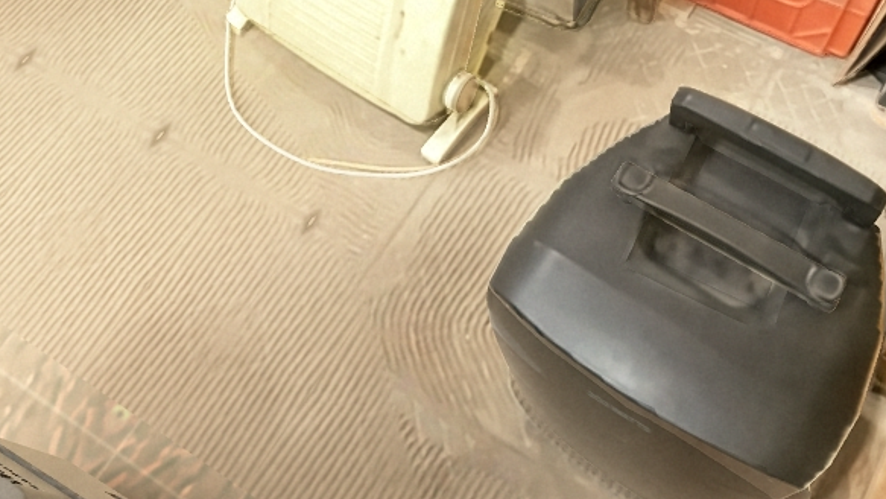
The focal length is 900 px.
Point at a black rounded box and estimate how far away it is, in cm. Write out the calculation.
Pixel: (642, 358)
Edges: (535, 211), (864, 399)
Size in the image = √((864 - 535)² + (399 - 211)²) = 379 px
Actual size ≈ 32.8 cm
Depth = focal length · actual size / size in the image = 900 · 32.8 / 379 = 77.9 cm
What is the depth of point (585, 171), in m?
0.858
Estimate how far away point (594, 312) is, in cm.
76.2
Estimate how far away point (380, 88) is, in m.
1.386
